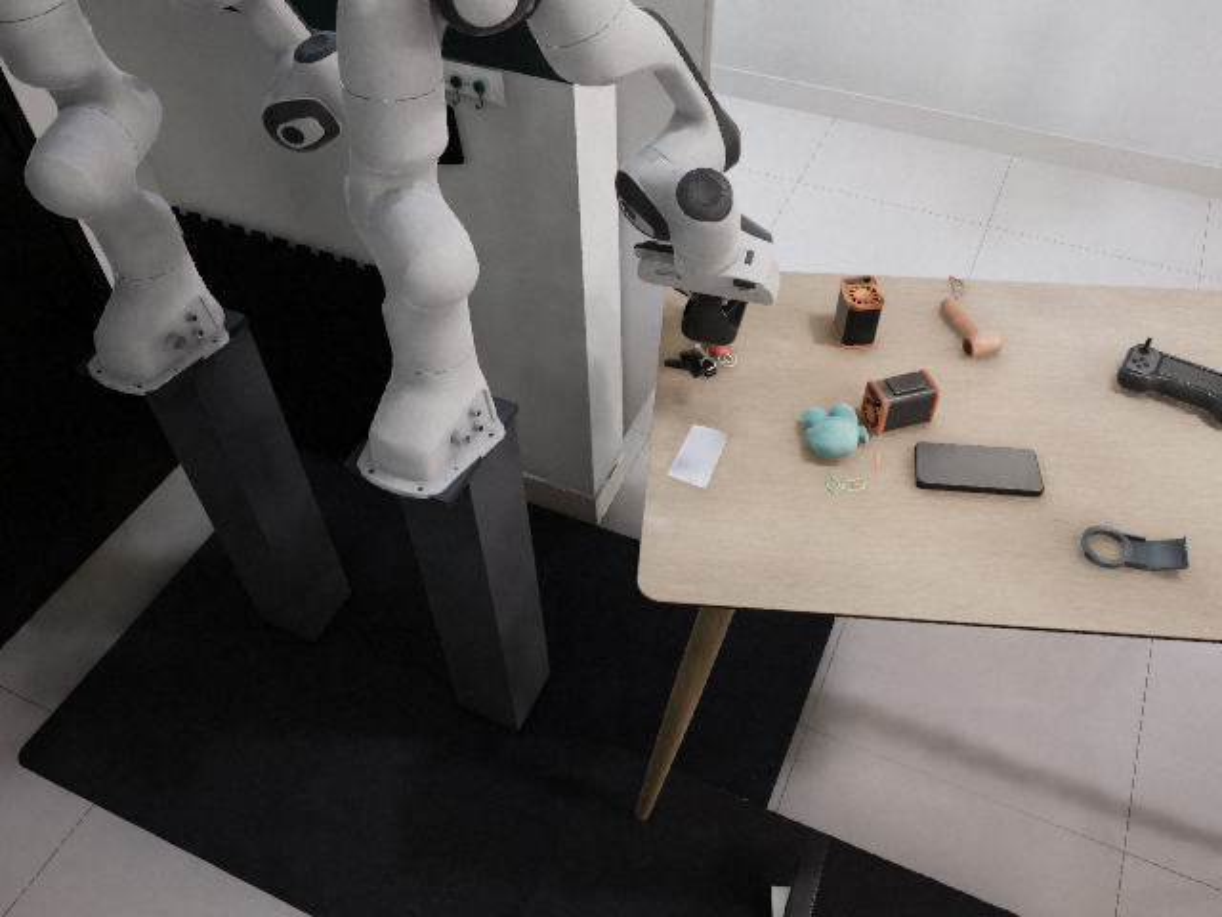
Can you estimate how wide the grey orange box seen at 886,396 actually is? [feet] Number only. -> 0.4
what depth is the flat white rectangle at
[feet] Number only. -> 5.0
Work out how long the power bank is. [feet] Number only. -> 0.6
